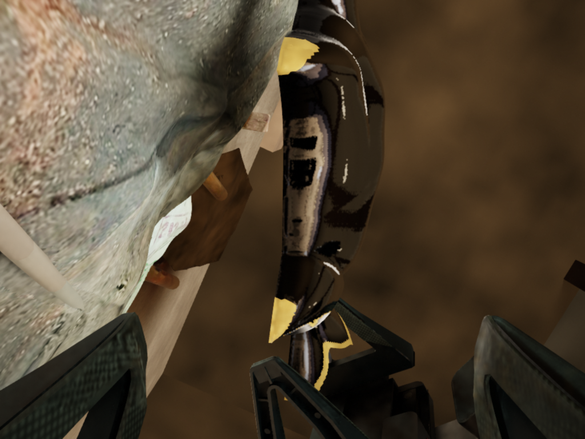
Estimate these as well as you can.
[request] Which one is less deep in the scene, the shiny black ornament located at column 319, row 119 or the long thin brown cylinder located at column 9, row 230?
[reply] The long thin brown cylinder.
[request] Looking at this photo, what's the depth of the spot at column 359, row 58 (millimetres)?
[reply] 138 millimeters.
[request] which is deeper the spot at column 362, row 200 or the spot at column 46, row 5
[reply] The spot at column 362, row 200.
[request] Could you tell me how far apart the long thin brown cylinder located at column 9, row 230 and the spot at column 362, row 200 really are (millimetres)?
[reply] 112 millimeters.
